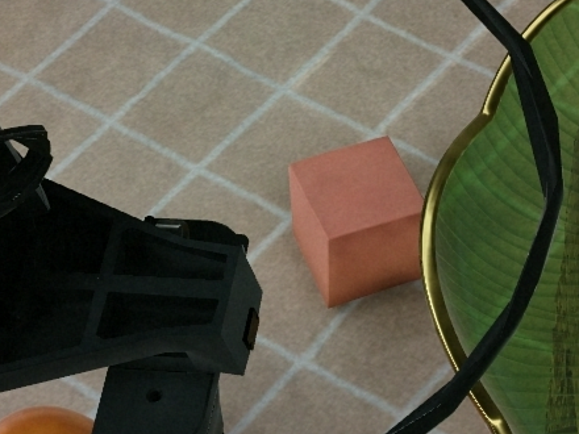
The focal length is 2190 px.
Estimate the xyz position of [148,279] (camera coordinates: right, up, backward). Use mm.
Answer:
(-28, -12, -425)

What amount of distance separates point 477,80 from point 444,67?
0.044 feet

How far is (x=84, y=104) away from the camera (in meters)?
0.764

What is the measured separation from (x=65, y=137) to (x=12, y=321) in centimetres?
32.8

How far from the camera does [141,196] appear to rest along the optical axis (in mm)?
734

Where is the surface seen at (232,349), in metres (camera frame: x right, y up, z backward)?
(-0.011, -0.026, -0.423)

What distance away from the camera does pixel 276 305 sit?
0.698 m

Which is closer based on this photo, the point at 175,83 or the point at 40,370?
the point at 40,370

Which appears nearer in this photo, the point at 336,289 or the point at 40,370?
the point at 40,370

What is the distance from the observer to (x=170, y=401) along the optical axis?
17.09 inches

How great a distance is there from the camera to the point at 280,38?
784 millimetres

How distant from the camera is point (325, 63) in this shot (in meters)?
0.776

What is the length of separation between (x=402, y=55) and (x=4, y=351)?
37.1cm

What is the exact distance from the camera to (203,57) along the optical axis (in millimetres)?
778

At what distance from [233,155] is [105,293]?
32.2 centimetres

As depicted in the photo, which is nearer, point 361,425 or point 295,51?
point 361,425

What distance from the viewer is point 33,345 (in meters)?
0.429
